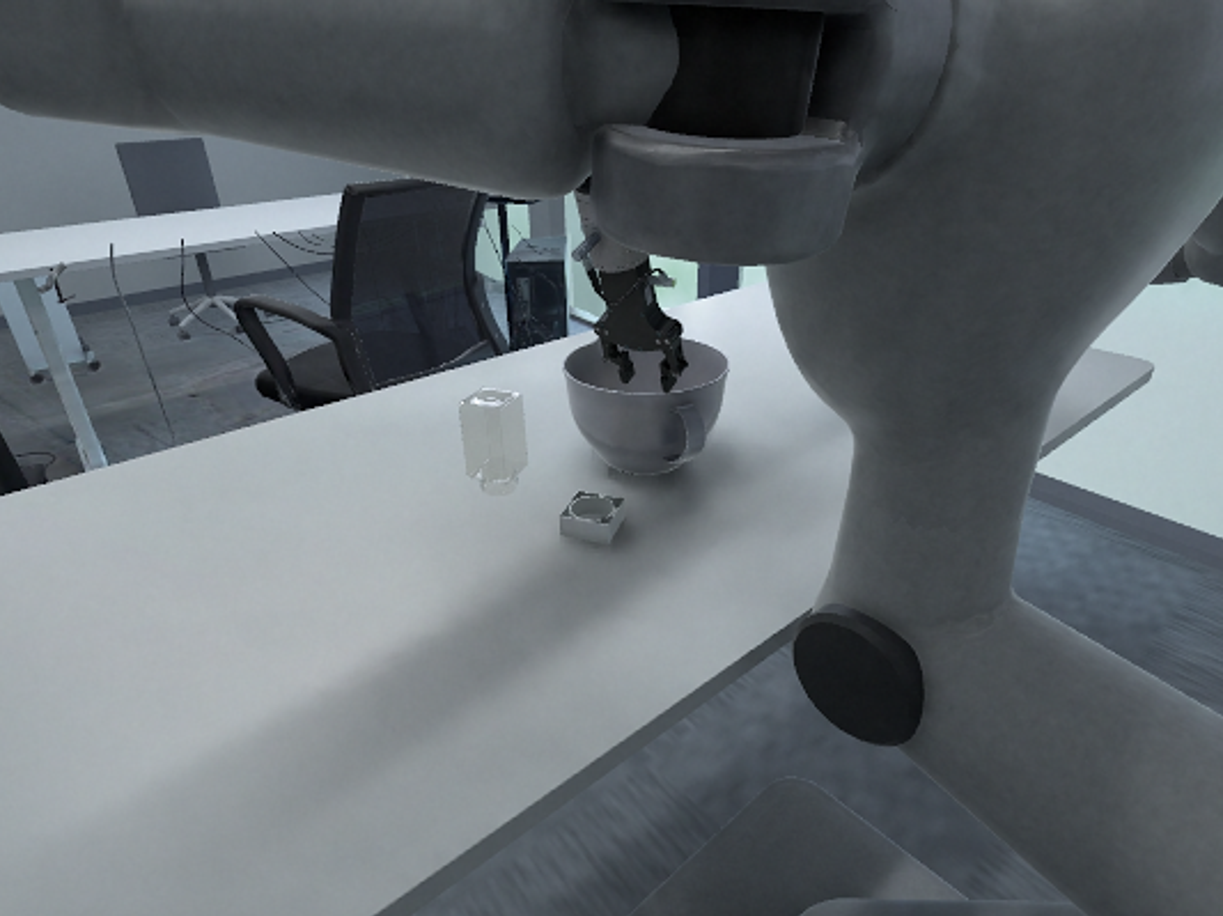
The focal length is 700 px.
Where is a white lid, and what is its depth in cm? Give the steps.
Location: (593, 526)
Opposite edges: (560, 512), (621, 522)
Apparent size = sqrt((621 - 560)^2 + (522 - 512)^2) = 62 px
Actual size ≈ 6.9 cm
Distance = focal length * actual size / apparent size = 700 * 6.9 / 62 = 77.9 cm
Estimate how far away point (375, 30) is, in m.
0.239
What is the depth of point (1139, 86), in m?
0.261
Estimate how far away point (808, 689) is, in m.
0.540
